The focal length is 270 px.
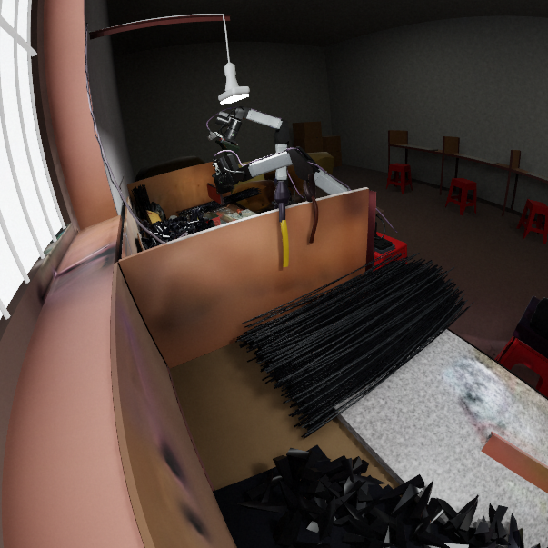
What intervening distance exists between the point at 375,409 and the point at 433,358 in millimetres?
188

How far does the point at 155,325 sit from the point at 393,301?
556 millimetres

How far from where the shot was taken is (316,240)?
0.65 metres

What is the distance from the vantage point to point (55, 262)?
45.8 cm

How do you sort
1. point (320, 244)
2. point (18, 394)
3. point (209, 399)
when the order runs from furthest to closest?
1. point (320, 244)
2. point (209, 399)
3. point (18, 394)

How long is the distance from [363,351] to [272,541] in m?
0.40

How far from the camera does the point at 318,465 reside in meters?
0.38

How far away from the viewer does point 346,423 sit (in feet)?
1.39

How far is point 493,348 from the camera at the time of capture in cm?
125.8

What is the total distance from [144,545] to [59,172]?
872 millimetres

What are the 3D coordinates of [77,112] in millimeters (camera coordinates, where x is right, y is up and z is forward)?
(-590, 481, 557)

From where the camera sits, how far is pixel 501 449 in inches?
10.81

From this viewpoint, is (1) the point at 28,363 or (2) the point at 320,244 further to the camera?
(2) the point at 320,244

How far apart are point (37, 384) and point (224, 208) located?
1553 mm

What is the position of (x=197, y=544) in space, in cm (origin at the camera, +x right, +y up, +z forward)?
(-6.7, -23.8, 14.5)

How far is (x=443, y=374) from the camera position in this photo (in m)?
0.46

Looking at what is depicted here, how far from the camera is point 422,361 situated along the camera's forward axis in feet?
1.65

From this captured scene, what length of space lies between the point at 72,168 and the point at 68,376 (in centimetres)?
71.2

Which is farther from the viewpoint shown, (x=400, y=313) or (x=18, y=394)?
(x=400, y=313)

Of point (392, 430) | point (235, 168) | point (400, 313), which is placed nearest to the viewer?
point (392, 430)

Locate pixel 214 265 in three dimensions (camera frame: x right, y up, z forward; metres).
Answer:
(-0.123, 0.017, 0.548)

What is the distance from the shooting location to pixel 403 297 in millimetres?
595

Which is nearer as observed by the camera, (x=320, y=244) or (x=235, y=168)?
(x=320, y=244)
